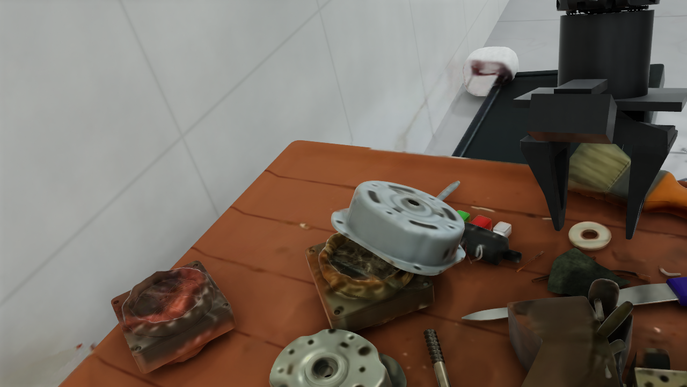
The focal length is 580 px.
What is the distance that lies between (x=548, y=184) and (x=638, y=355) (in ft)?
0.446

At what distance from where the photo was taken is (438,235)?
15.12 inches

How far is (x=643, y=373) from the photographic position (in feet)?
0.988

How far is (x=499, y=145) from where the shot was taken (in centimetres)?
111.8

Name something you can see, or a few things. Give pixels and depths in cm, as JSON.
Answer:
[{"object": "coil block", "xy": [148, 310], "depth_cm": 43.0}, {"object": "brown angular block", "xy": [545, 334], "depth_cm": 31.6}, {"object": "white container", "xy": [498, 67], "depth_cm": 128.7}, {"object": "white washer", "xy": [596, 226], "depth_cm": 44.4}, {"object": "light grey motor housing", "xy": [400, 219], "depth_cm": 38.4}]

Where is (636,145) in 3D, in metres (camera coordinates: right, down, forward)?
(0.185, -0.030, 0.368)

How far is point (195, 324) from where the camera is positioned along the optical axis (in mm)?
419

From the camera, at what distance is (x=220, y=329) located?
431 millimetres

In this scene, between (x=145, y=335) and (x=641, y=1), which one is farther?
(x=145, y=335)

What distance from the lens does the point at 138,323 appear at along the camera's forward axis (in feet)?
1.357

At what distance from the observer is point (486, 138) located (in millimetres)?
1152

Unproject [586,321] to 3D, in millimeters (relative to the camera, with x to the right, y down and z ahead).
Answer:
(130, 69, 312)

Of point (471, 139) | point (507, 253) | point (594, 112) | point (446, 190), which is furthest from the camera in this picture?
point (471, 139)

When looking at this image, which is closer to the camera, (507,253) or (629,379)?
(629,379)

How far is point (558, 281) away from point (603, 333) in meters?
0.110

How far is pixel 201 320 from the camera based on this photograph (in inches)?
16.62

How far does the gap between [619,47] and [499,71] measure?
37.65 inches

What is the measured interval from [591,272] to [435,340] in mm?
127
